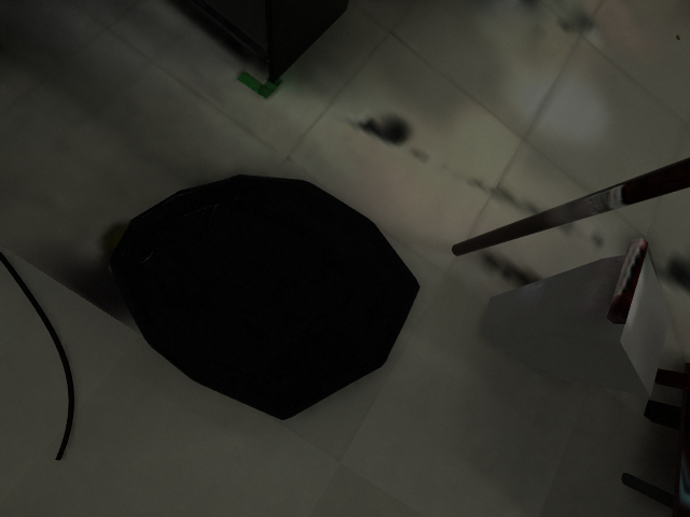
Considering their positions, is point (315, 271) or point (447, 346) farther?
point (447, 346)

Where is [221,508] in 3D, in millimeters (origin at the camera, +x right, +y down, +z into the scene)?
(-195, 397, 477)

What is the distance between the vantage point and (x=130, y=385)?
1.570 feet

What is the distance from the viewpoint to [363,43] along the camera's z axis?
67.1 centimetres

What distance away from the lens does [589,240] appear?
71.5 cm

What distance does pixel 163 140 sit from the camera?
0.548m

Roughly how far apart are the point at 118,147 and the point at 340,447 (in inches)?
25.84

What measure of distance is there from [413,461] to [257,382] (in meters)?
0.340

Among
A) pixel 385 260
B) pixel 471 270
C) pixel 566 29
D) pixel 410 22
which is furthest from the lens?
pixel 566 29

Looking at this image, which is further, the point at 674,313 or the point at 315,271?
the point at 674,313

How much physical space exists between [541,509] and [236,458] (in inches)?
23.22

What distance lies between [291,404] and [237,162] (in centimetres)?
43.6

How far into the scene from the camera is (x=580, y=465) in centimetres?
61.8

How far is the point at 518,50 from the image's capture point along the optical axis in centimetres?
76.4

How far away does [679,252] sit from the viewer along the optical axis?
769 mm

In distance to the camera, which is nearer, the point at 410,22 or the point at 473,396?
the point at 473,396

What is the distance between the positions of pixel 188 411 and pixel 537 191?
84.2cm

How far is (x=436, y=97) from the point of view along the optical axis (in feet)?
2.259

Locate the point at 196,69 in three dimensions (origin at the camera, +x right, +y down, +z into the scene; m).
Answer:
(-0.286, -0.365, 0.582)

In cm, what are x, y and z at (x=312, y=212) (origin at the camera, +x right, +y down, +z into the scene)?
(-5.1, -7.1, 46.4)

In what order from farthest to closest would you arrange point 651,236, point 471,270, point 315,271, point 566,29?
1. point 566,29
2. point 651,236
3. point 471,270
4. point 315,271

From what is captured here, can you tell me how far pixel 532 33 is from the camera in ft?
2.570

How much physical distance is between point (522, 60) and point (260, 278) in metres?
0.843
